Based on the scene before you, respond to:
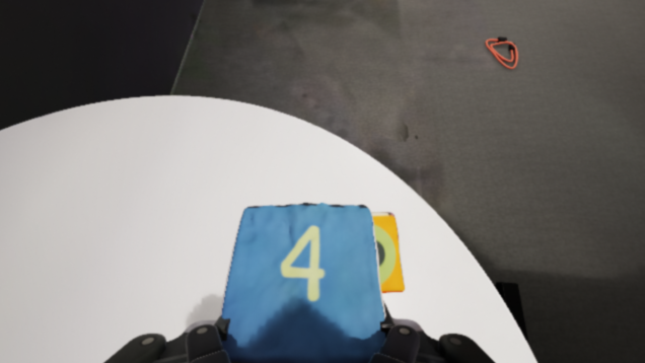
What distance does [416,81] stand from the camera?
4.544 ft

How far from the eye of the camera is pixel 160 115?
395mm

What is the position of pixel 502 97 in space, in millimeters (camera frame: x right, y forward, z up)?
(955, 1351, 444)

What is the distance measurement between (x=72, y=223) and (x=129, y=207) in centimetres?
7.1

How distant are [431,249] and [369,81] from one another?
123.2cm

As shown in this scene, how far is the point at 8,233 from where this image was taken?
1.064 ft

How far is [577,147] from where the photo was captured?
1.241 metres

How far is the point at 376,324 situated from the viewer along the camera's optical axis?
114 millimetres

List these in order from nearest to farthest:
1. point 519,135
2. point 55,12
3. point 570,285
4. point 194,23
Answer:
point 55,12 → point 570,285 → point 519,135 → point 194,23

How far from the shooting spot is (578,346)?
925 millimetres

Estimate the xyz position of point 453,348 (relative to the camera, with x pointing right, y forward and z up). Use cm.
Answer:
(4.9, 9.4, -6.2)

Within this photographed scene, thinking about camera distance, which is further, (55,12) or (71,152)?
(55,12)

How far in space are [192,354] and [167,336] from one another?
0.261 m

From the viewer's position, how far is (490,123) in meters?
1.288

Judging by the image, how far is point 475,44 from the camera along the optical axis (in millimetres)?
1499

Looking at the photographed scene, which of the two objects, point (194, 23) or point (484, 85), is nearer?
point (484, 85)

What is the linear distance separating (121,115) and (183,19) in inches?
52.21

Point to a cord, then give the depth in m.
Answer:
(513, 48), 1.460 m
